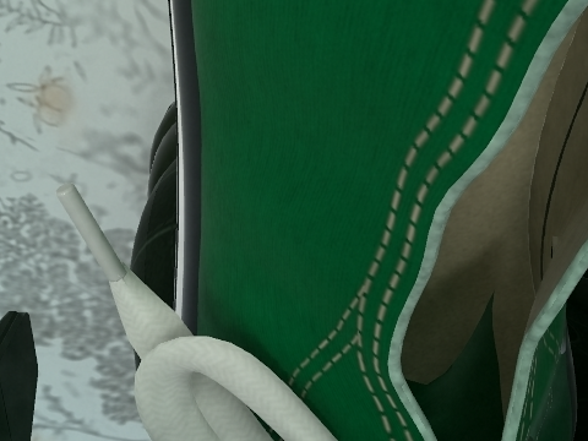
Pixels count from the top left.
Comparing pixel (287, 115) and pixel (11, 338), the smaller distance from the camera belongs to pixel (287, 115).
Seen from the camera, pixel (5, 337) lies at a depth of 13.6 centimetres.
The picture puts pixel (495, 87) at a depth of 7.2 centimetres.
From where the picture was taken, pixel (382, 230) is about 9.7 centimetres away.
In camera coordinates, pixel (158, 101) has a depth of 30.1 centimetres.
